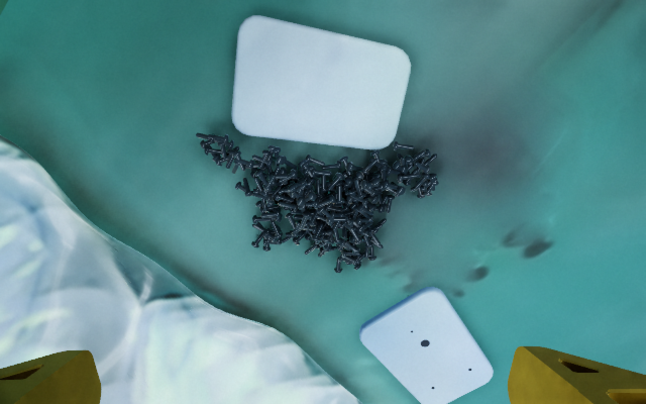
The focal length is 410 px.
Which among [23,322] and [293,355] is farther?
[293,355]

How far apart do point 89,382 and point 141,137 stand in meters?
0.11

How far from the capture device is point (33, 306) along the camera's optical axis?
0.16 m

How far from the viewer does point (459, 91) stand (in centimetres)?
16.9

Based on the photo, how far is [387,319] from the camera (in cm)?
20.6

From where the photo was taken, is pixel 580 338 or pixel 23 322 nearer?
pixel 23 322

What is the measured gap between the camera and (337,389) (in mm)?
215

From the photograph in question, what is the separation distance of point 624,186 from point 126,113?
220 mm

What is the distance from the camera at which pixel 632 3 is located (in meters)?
0.16

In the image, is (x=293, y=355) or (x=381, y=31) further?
(x=293, y=355)

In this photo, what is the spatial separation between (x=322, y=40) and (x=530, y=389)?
13.1 cm

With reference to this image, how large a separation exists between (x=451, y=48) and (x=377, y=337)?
0.14 metres

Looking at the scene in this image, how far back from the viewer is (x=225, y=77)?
0.547ft

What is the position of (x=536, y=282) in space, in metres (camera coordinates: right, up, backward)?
(0.105, -0.040, -0.203)

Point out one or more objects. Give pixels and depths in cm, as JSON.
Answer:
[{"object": "small white cover", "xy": [274, 56], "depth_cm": 15.9}, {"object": "white plastic cover", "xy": [431, 370], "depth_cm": 21.9}]

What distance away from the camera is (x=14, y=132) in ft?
0.57

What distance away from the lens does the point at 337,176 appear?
0.17 meters

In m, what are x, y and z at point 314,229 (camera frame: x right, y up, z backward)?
(-0.004, -0.012, -0.180)
